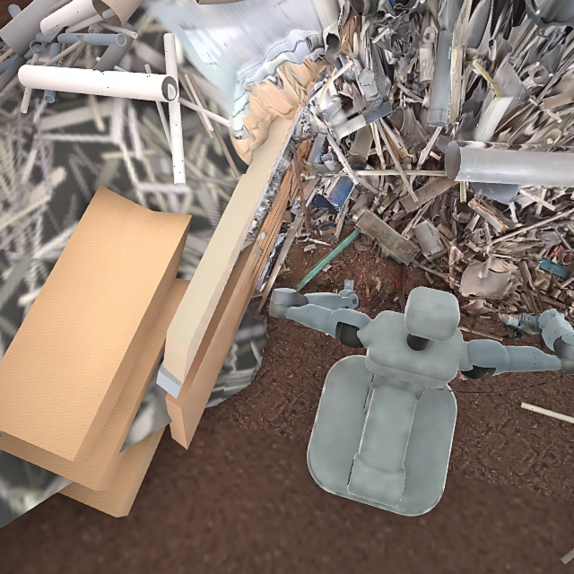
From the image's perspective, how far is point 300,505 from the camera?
228.2cm

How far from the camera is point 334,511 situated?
2.263m

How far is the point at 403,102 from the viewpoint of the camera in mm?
2513

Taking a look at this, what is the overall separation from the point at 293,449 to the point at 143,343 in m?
0.854

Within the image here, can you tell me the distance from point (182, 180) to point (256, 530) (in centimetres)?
158.6

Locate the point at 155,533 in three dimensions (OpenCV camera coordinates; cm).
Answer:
(-59.2, 110.9, 228.2)

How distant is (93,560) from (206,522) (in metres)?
0.526

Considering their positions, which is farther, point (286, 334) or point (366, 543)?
point (286, 334)

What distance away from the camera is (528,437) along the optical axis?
2317mm

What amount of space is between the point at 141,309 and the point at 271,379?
2.353 ft

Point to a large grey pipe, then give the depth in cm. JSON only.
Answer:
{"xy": [526, 169], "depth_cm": 223.5}

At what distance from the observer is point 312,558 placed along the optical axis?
220.5 centimetres

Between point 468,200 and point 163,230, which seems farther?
point 468,200

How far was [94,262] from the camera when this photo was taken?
231.2 cm

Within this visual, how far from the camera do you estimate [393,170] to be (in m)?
2.500

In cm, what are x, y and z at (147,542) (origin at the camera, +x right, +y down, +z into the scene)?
(-62.5, 114.4, 227.1)

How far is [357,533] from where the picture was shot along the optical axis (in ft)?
7.308

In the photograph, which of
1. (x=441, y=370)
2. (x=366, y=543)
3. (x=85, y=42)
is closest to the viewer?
(x=441, y=370)
